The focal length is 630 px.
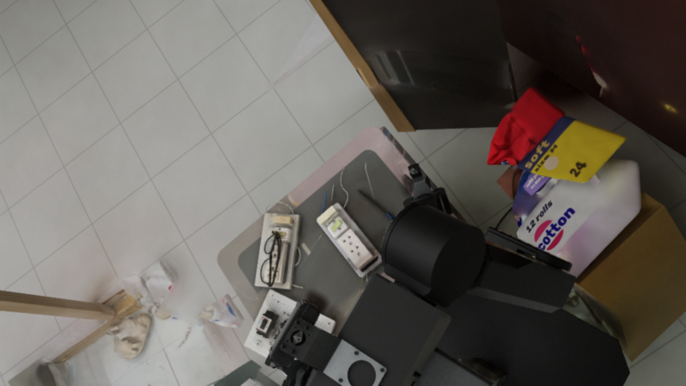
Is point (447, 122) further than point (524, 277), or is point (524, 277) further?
point (447, 122)

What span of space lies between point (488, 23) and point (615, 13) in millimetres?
353

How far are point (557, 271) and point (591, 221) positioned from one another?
0.52 meters

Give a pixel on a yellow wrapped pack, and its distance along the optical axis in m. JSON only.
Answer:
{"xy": [574, 155], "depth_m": 1.559}

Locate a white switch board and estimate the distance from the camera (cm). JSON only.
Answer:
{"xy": [346, 228], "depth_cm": 162.8}

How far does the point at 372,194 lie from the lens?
1670 mm

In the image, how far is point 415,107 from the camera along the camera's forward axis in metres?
2.06

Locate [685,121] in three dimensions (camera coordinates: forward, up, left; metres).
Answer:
(1.795, 0.202, -0.972)

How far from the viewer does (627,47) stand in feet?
5.53

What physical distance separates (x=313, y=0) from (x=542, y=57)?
101.1 cm

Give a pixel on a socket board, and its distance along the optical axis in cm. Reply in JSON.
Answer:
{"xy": [290, 236], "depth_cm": 167.4}

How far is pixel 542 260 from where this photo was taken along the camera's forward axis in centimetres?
117.7

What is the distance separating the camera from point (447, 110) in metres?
2.07

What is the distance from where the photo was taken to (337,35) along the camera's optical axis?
1.61 meters

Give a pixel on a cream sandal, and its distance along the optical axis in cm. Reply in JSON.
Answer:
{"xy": [136, 341], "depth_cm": 232.4}

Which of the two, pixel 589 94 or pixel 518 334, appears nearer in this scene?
pixel 518 334

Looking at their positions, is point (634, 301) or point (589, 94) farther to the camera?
point (589, 94)

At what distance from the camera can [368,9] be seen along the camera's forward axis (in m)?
1.48

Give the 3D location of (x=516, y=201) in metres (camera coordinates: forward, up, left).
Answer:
(1.671, -0.022, -0.459)

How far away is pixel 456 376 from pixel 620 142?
88.1 centimetres

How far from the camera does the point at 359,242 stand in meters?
1.60
